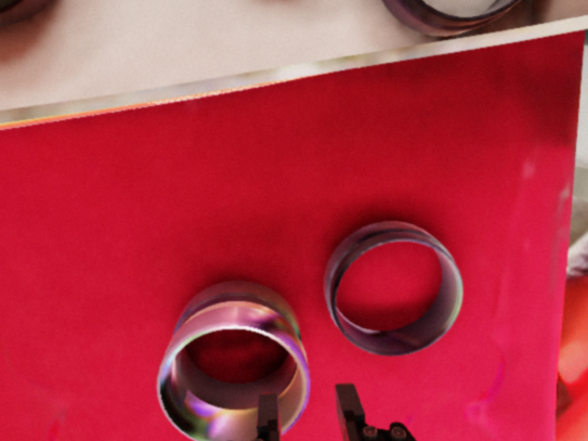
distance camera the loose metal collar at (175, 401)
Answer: 19.0 cm
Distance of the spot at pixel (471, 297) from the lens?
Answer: 23.1 cm
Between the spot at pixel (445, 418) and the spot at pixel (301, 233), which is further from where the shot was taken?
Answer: the spot at pixel (445, 418)
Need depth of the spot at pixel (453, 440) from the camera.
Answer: 26.2 cm
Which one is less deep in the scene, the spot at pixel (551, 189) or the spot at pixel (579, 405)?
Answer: the spot at pixel (551, 189)
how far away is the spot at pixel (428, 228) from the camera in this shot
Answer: 21.6 cm
